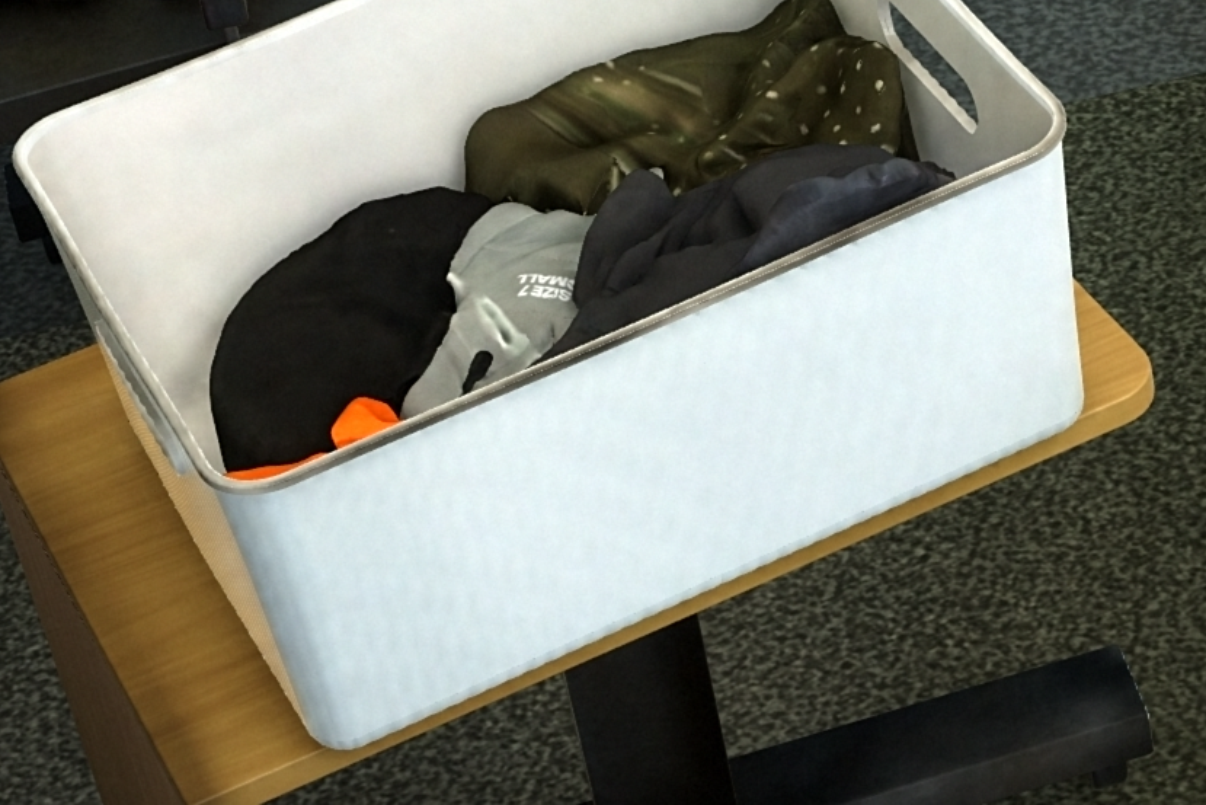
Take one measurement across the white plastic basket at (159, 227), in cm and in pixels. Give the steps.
True size ≈ 40.0 cm
Edges: (148, 456), (1021, 64)
Size in pixels = √((1021 − 148)² + (456 − 64)²) = 957 px
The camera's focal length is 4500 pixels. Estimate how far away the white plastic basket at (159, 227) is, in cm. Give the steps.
Distance = focal length × true size / size in pixels = 4500 × 40.0 / 957 = 188.1 cm
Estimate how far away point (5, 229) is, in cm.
332.6
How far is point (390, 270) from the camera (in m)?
2.018
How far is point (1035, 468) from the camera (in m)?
2.960
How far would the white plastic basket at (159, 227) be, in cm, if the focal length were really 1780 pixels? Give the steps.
Distance = focal length × true size / size in pixels = 1780 × 40.0 / 957 = 74.4 cm
